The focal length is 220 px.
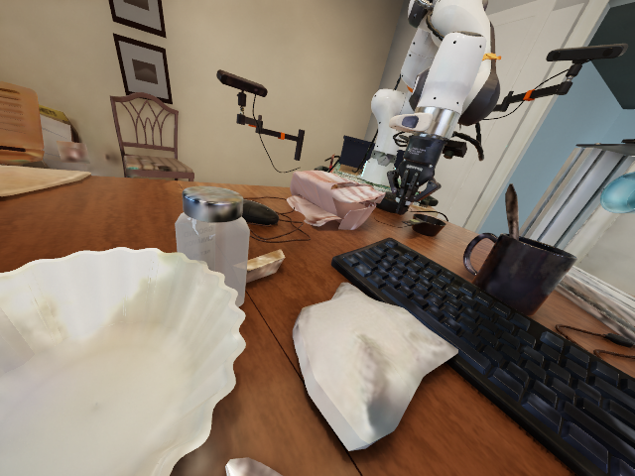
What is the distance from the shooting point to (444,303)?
26.0 centimetres

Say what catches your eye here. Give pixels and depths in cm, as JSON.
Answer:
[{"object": "flat tan sheet", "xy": [36, 178], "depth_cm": 35.5}, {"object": "black measuring cup", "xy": [426, 229], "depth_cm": 54.1}, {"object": "black keyboard", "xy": [520, 366], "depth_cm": 19.8}, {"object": "black mug", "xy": [536, 269], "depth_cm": 27.8}]

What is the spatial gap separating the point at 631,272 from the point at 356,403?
2008 millimetres

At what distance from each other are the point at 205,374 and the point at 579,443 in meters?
0.249

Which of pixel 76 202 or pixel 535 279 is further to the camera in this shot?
pixel 76 202

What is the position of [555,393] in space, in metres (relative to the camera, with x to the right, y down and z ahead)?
(0.193, 0.126, 0.176)

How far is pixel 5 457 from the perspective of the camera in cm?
9.4

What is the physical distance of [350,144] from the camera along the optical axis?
5.235 ft

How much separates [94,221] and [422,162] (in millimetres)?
570

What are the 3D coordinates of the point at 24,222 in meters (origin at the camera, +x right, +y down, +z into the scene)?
(-0.344, -0.018, 0.255)

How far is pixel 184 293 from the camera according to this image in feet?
0.507

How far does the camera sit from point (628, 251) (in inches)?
47.32

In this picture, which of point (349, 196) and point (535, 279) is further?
point (349, 196)

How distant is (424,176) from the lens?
48.6 cm

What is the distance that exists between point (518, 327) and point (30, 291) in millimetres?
407

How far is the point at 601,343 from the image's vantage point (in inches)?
11.28

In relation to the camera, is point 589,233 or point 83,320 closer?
point 83,320

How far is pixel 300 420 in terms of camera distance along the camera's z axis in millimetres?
137
